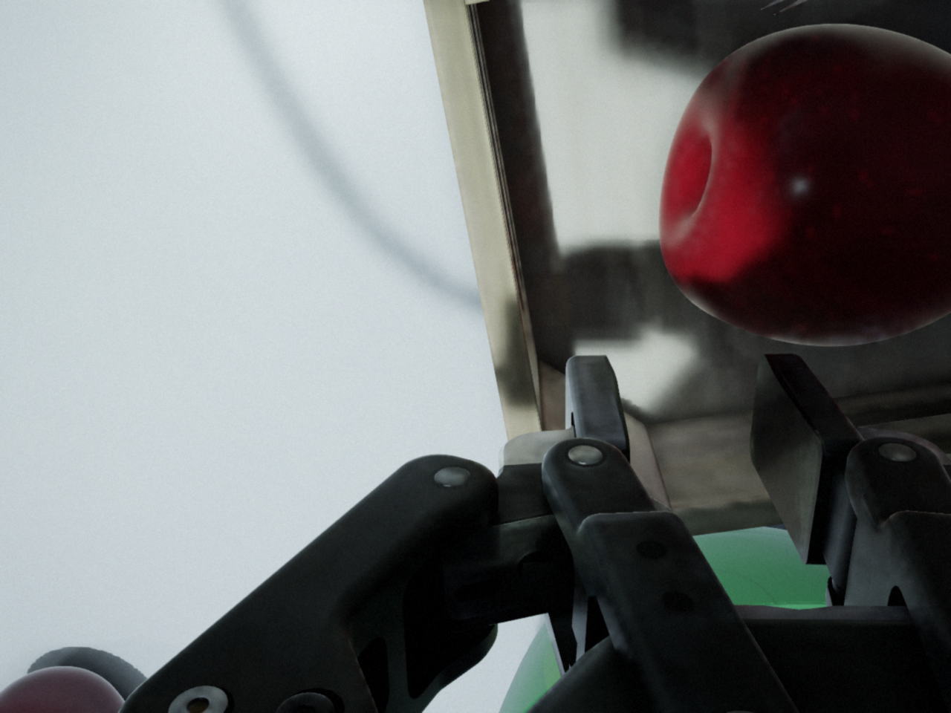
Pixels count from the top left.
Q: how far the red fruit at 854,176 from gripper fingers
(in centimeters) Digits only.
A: 5.7
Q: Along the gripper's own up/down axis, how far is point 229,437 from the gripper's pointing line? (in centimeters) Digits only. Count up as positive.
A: -6.0
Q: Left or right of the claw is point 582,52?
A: left
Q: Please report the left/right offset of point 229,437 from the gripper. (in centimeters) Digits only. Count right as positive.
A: -11.9
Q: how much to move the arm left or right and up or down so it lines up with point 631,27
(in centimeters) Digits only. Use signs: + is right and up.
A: -0.1, 6.2
